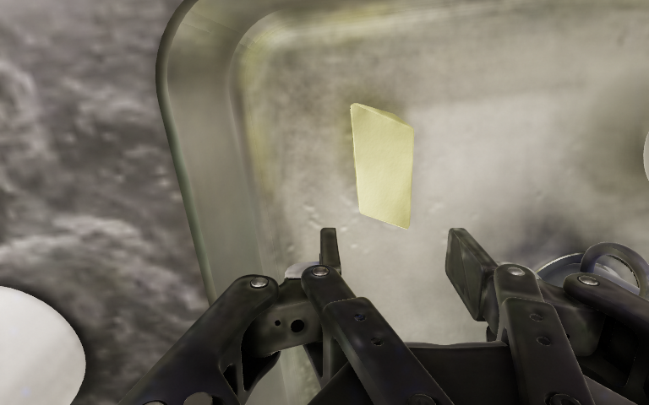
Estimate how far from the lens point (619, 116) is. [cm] approximately 29.4 cm
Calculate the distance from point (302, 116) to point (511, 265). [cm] approximately 19.9 cm
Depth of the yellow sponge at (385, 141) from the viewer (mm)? approximately 256 mm
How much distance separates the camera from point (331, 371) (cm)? approximately 10.0 cm
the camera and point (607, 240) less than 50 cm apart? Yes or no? yes
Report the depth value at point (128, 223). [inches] approximately 6.5 in
